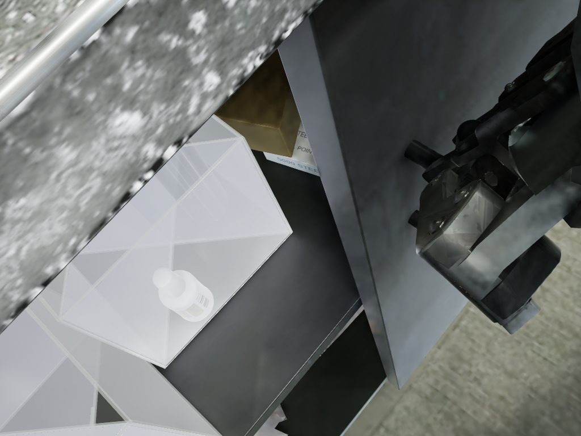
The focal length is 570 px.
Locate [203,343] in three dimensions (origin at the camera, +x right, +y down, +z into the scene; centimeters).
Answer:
(-6.9, 10.0, 45.5)

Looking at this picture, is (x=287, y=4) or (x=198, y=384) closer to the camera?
(x=287, y=4)

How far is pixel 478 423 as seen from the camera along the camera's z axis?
0.831 m

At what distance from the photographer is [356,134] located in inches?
7.95

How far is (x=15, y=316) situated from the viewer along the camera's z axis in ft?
0.342

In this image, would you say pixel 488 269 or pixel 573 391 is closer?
pixel 488 269

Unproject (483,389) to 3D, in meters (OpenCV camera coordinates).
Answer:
(0.287, 0.256, 0.848)

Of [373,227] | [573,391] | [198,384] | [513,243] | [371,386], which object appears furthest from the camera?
[573,391]

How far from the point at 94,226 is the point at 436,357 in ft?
2.769

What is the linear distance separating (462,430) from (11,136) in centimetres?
86.6

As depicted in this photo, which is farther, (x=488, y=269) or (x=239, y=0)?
(x=488, y=269)

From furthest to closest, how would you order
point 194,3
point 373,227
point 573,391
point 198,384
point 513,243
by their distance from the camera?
point 573,391, point 198,384, point 373,227, point 513,243, point 194,3

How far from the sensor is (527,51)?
312 millimetres

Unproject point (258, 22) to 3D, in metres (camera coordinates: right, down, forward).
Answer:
(-0.006, -0.037, 0.109)

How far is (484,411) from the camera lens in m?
0.836

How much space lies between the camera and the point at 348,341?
2.580 feet

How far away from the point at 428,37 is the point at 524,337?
771mm

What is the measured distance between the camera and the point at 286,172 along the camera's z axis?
50.3 cm

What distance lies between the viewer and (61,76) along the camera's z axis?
0.083 m

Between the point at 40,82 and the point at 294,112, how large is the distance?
402 millimetres

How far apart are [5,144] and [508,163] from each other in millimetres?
137

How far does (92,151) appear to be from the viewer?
0.096 metres
